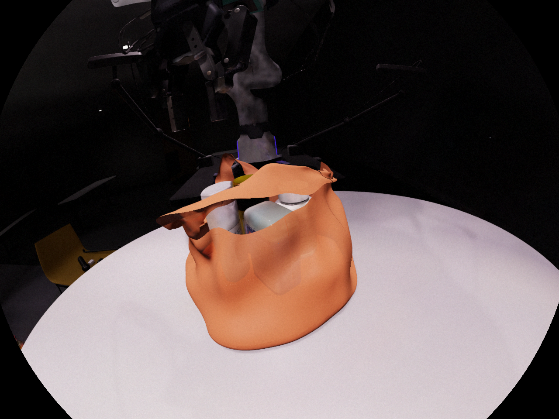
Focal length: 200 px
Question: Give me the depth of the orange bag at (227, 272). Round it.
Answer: about 6 in

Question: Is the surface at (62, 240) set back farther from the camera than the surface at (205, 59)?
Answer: yes

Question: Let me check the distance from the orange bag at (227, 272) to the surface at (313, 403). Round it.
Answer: about 5 in

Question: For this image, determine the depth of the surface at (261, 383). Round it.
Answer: about 5 in

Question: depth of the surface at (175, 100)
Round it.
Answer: about 6 in

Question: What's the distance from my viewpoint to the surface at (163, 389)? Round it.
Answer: about 4 in

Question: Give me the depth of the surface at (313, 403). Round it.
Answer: about 4 in

